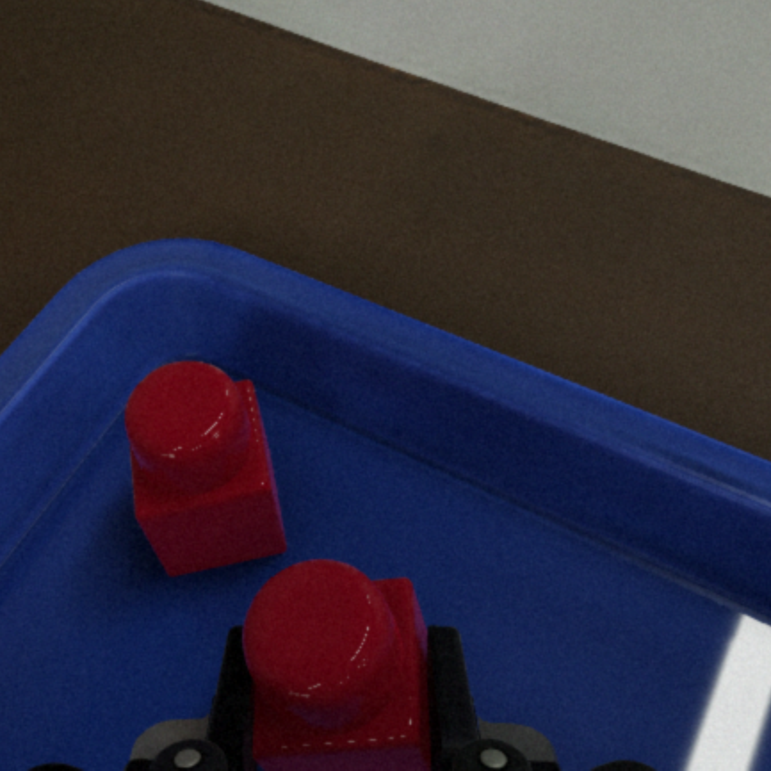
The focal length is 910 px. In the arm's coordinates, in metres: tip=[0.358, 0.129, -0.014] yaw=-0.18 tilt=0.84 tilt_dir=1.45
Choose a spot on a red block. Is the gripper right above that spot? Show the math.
Red block: pixel (191, 431)
Going straight down, the gripper lands at: (355, 705)
Error right in the image ≈ -0.031 m
Error up in the image ≈ 0.044 m
Image right, in the arm's axes = (cos(yaw), sin(yaw)) = (cos(-0.18), sin(-0.18)) = (0.984, -0.179)
Image up, in the arm's axes = (-sin(yaw), cos(yaw)) = (0.179, 0.984)
Move = error right × image right + error up × image up = -0.031 × (0.984, -0.179) + 0.044 × (0.179, 0.984) = (-0.023, 0.049) m
Goal = tip + move = (0.358, 0.129) + (-0.023, 0.049) = (0.335, 0.178) m
Length of the move = √((-0.023)² + 0.049²) = 0.054 m
Lined up (within 0.02 m)? 0.054 ≥ 0.02, so no
